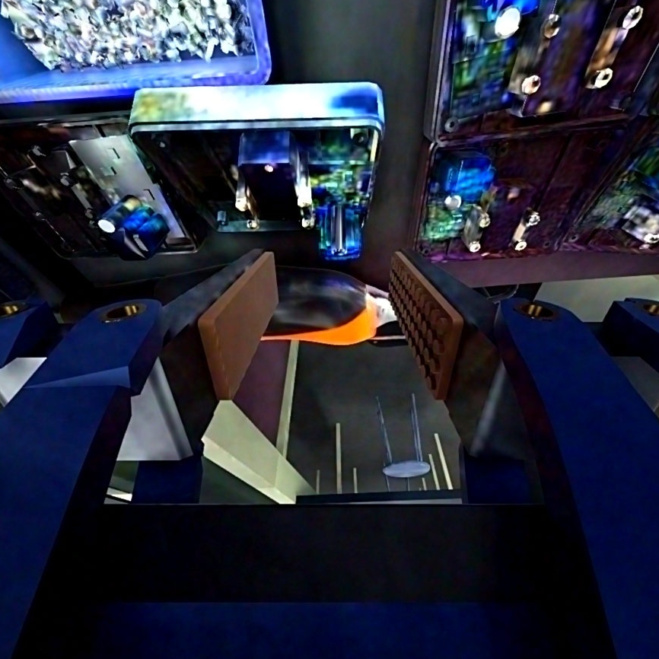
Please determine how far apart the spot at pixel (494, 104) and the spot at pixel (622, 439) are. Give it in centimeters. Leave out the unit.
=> 14.9
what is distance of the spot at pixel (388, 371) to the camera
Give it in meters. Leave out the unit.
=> 1.728
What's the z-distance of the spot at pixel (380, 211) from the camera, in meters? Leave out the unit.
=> 0.163
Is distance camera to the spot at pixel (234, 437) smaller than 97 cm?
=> Yes.
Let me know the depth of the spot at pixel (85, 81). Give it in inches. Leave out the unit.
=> 3.6
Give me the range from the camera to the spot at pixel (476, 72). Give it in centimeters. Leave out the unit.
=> 9.8
